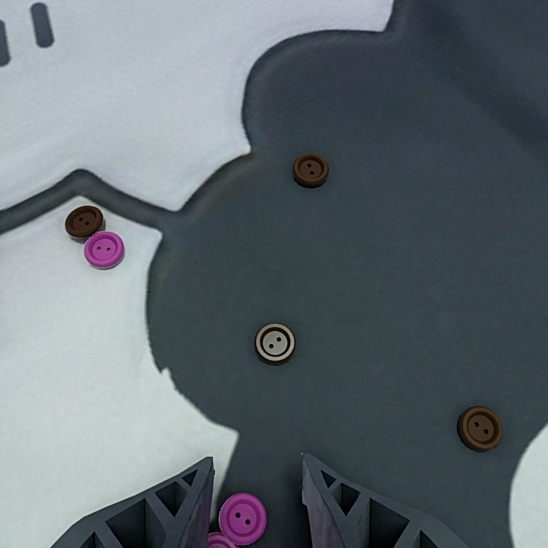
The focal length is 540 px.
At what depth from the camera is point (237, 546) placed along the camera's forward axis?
12.8 centimetres

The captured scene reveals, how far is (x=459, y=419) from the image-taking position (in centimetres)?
14.1

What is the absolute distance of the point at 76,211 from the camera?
15.8 cm

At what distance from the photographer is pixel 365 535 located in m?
0.09

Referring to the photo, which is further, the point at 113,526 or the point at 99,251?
the point at 99,251

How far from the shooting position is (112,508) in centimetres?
8.3

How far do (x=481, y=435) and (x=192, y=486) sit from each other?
81mm

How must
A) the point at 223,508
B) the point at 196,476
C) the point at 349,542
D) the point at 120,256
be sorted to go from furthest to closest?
the point at 120,256
the point at 223,508
the point at 196,476
the point at 349,542

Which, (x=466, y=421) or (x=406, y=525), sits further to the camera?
(x=466, y=421)

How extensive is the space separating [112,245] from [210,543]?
0.08m

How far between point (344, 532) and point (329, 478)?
0.089ft

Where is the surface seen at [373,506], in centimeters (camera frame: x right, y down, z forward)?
(1.6, 3.8, 8.9)

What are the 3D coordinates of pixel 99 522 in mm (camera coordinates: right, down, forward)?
(-25, 36, 78)

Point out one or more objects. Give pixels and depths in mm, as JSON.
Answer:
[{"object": "pink button", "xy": [234, 530], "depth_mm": 128}, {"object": "brown button", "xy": [80, 228], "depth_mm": 156}]

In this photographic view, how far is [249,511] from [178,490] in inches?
1.56

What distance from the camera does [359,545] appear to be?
82 mm

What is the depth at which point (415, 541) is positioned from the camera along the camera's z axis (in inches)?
2.94

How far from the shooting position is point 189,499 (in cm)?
8.8
